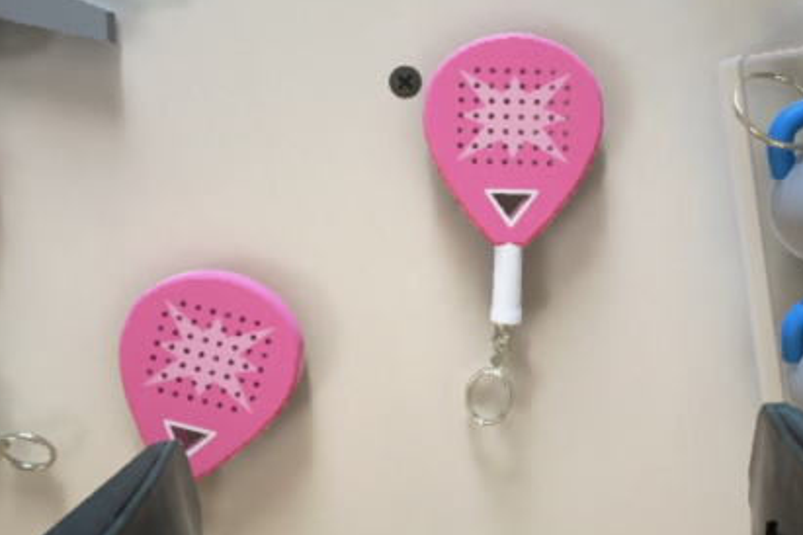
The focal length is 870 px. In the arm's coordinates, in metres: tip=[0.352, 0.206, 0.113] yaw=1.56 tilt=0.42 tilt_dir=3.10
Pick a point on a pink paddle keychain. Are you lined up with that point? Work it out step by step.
Pink paddle keychain: pixel (442, 106)
Going straight down, the gripper lands at: (451, 282)
Gap right in the picture ~ 0.001 m
Gap up in the picture ~ 0.044 m
Picture right, in the arm's axes = (cos(yaw), sin(yaw)) = (cos(1.56), sin(1.56)) = (0.011, 1.000)
Picture up, in the arm's axes = (-sin(yaw), cos(yaw)) = (-1.000, 0.011)
Move = gap right * picture right + gap up * picture up = 0.001 * (0.011, 1.000) + 0.044 * (-1.000, 0.011) = (-0.044, 0.001) m
Goal = tip + move = (0.352, 0.206) + (-0.044, 0.001) = (0.308, 0.207) m
Length of the move = sqrt((-0.044)**2 + 0.001**2) = 0.044 m
Lined up (within 0.02 m)? 0.044 >= 0.02, so no
